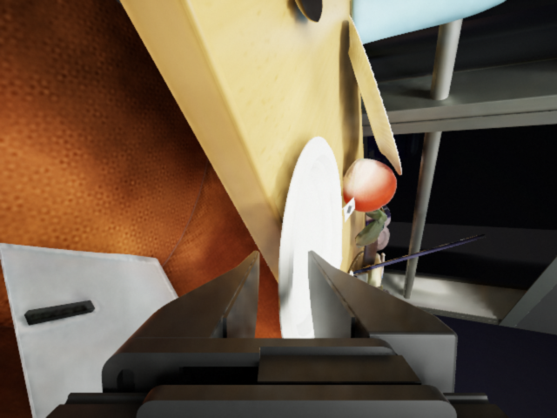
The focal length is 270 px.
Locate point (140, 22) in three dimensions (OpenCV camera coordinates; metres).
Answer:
(-0.050, -0.068, 0.096)

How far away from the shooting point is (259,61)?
13.3cm

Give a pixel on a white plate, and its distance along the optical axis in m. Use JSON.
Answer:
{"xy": [373, 101], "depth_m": 0.309}

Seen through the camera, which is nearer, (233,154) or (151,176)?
(233,154)

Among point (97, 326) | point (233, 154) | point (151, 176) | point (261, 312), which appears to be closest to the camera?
point (233, 154)

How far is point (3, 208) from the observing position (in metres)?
0.258

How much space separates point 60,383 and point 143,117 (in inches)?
12.93

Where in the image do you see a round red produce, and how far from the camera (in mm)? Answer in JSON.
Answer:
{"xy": [368, 177], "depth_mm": 345}

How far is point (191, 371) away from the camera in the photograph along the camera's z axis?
0.180ft

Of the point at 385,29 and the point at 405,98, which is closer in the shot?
the point at 385,29

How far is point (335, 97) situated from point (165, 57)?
24.3cm

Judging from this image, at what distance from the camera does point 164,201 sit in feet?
1.452

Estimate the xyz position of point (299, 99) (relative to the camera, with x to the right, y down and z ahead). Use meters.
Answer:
(0.015, -0.079, 0.192)

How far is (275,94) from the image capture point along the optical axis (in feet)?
0.499

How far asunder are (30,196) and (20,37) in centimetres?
15.4

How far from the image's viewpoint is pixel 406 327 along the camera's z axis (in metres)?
0.061

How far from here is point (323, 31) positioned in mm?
246

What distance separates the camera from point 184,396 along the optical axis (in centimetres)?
4.2

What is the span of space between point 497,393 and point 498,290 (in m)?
0.414
